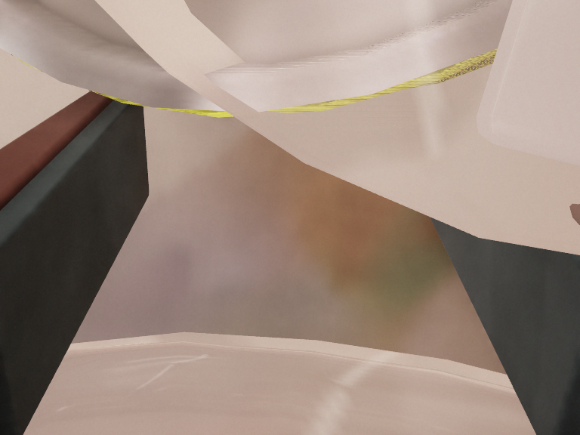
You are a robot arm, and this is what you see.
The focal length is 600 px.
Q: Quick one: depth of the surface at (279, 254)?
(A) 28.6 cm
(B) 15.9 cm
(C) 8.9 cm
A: B
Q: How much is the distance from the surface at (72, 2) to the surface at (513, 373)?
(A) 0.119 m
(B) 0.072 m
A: B
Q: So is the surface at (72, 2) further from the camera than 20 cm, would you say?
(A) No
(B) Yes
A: A
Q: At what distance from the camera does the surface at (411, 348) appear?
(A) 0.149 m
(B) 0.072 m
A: A
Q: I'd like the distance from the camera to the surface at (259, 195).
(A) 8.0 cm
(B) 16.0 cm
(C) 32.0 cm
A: B
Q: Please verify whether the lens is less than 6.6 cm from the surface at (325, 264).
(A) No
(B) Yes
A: A
